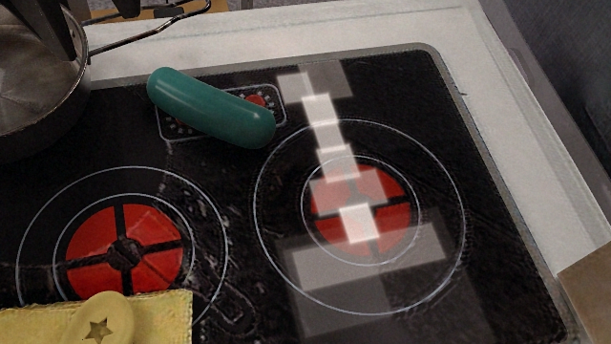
1. Let me know the length of the teal green cylinder. In mm, please. Leave out the unit.
69
2. Ignore everything else; how wide is the teal green cylinder, in mm? Leave out the unit.
23
3. camera to the yellow brush distance pls
In mm, please. Leave out the unit.
208
